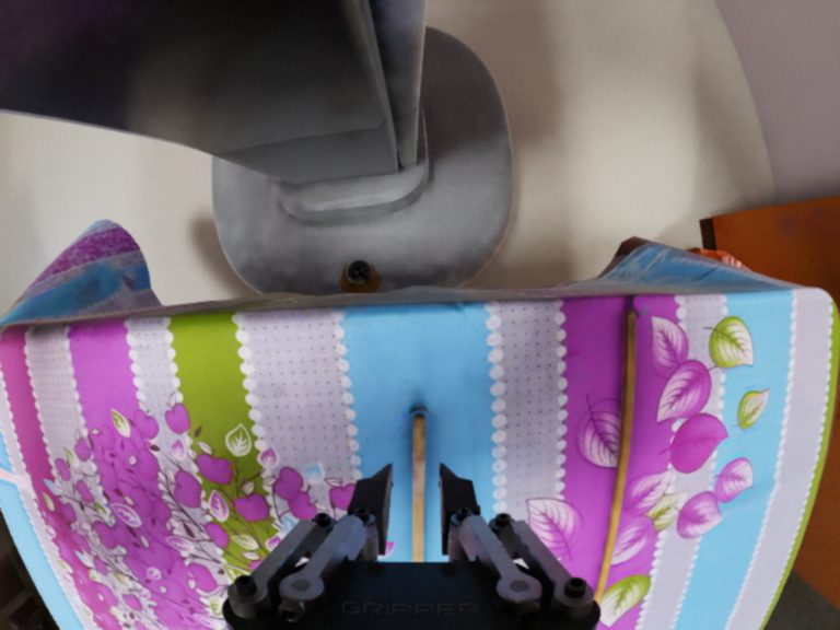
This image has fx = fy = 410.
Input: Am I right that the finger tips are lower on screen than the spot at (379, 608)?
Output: No.
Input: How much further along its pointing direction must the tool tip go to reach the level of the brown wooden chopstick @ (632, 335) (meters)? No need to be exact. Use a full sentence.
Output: To be level with the brown wooden chopstick @ (632, 335), the gripper must still advance 0.01 metres.
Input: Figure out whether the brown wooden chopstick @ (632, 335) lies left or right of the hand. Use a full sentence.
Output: Relative to my fingers, the brown wooden chopstick @ (632, 335) is on my right.
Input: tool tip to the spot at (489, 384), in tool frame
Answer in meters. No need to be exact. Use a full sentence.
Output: From the current fingertip position, the spot at (489, 384) is reached by moving 0.04 metres to the right, 0.04 metres up and 0.02 metres forward.
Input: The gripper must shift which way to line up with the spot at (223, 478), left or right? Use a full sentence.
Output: To line up with the spot at (223, 478), the gripper must shift left.
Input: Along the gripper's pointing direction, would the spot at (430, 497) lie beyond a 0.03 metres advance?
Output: no
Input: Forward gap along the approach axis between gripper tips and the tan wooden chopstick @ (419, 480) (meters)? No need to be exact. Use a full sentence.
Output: The approach depth from the fingertips to the tan wooden chopstick @ (419, 480) is about 0.01 metres.
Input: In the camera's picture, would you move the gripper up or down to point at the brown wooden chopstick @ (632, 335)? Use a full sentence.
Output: To line up on the brown wooden chopstick @ (632, 335), the camera view shows the gripper should go up.
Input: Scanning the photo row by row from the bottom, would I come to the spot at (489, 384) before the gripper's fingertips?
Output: No.
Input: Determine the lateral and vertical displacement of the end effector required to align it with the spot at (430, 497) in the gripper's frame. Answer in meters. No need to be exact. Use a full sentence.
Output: To point right at the spot at (430, 497), I need to shift 0.01 metres to the right and 0.03 metres down.
